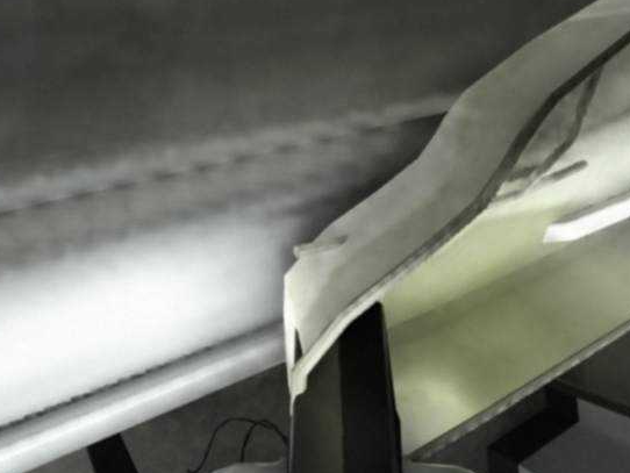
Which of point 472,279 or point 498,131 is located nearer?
point 498,131

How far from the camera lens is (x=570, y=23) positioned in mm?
108

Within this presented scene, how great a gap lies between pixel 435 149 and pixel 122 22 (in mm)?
56

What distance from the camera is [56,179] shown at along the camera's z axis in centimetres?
8.6

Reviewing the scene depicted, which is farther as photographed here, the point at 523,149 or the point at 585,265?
the point at 585,265

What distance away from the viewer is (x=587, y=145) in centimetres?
13.8

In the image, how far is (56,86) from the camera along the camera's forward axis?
0.083 metres

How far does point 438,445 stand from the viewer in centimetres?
10.3

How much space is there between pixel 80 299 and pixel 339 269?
43 mm

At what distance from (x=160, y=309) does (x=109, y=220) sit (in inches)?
0.70

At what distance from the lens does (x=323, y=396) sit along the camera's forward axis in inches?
3.03

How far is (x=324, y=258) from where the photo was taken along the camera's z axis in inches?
3.61

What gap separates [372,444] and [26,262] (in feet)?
0.194

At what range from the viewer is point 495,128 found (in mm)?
91

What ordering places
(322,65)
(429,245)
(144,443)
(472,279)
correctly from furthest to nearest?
(144,443) → (472,279) → (322,65) → (429,245)

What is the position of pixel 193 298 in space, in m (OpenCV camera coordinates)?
(-0.022, 0.011, 0.102)

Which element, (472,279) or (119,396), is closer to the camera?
(119,396)

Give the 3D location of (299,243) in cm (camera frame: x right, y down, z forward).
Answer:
(-0.3, 0.1, 11.1)

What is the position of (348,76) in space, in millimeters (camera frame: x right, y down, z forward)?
(6, -30, 106)

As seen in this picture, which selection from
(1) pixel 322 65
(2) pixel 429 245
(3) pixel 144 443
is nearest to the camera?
(2) pixel 429 245

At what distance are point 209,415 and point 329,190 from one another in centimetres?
176.2

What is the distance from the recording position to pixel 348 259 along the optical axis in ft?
0.291

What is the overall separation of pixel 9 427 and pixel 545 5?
13.7 centimetres
